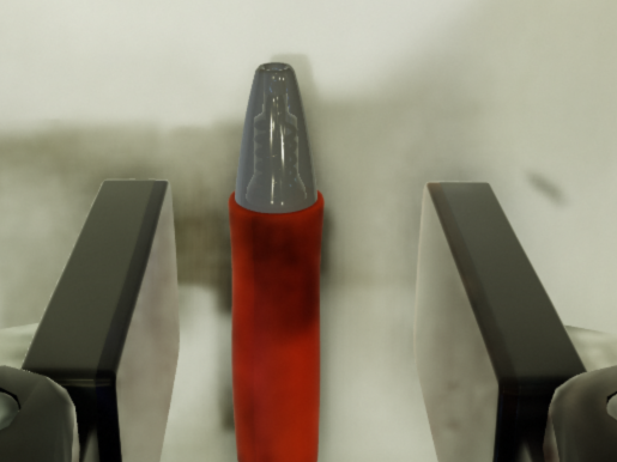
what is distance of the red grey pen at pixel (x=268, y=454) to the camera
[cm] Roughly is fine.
12 centimetres

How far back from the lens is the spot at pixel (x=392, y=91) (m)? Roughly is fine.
0.11 metres

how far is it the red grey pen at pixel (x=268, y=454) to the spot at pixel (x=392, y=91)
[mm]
48 millimetres

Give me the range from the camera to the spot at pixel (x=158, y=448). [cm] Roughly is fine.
9 centimetres

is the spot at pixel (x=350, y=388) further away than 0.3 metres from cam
no

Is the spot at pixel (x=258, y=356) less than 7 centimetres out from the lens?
no

